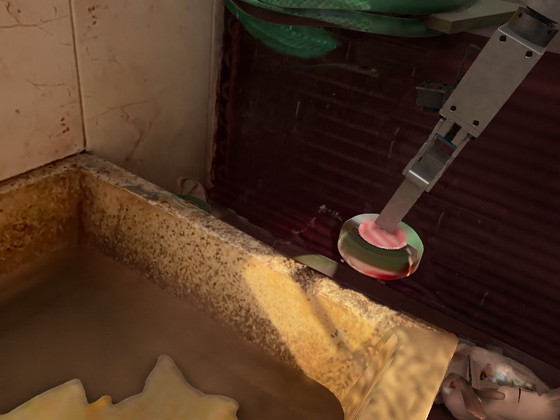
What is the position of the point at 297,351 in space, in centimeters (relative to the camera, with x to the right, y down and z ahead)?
(1.8, 15.0, 50.9)

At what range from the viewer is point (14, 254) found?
57.7 cm

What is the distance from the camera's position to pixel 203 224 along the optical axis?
0.54m

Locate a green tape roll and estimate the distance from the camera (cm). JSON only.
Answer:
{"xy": [370, 249], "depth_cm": 48.9}

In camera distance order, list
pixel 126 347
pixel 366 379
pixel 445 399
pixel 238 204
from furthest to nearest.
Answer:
pixel 238 204
pixel 445 399
pixel 126 347
pixel 366 379

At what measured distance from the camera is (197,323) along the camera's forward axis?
0.55 metres

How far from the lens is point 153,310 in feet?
1.83

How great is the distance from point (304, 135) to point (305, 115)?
3.4cm

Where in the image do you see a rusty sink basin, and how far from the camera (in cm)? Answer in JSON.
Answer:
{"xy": [356, 341], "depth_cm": 47.1}

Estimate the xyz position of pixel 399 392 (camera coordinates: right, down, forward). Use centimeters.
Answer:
(9.6, 14.6, 38.2)

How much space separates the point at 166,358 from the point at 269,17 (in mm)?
388

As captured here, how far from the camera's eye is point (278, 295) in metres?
0.50

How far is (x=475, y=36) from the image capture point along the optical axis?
556 mm

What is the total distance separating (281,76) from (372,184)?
0.695 feet

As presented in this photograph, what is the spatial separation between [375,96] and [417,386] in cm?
39.7

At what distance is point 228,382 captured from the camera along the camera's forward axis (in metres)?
0.49

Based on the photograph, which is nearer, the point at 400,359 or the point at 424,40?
the point at 400,359

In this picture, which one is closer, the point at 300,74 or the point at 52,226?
the point at 52,226

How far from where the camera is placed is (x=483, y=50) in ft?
1.27
